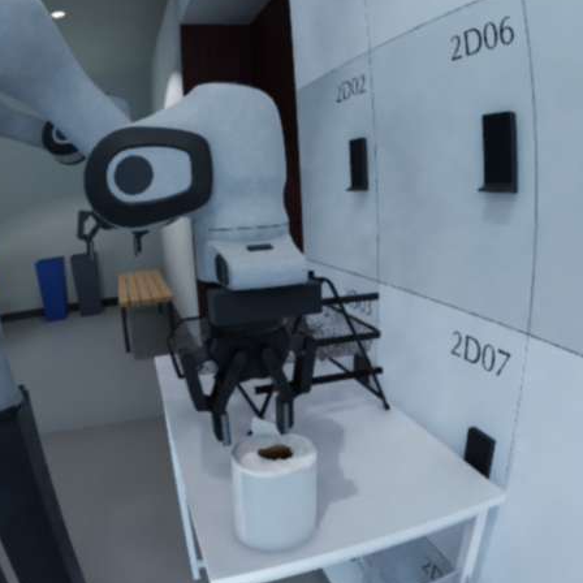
Which one's further back, the spot at pixel (323,225) or the spot at pixel (186,365)?
=> The spot at pixel (323,225) is the more distant one.
What's the depth to the toilet paper roll at (285,491)?
=> It's about 18.3 inches away.
How far from the camera would you say the spot at pixel (409,56) is?
=> Looks like 27.7 inches.
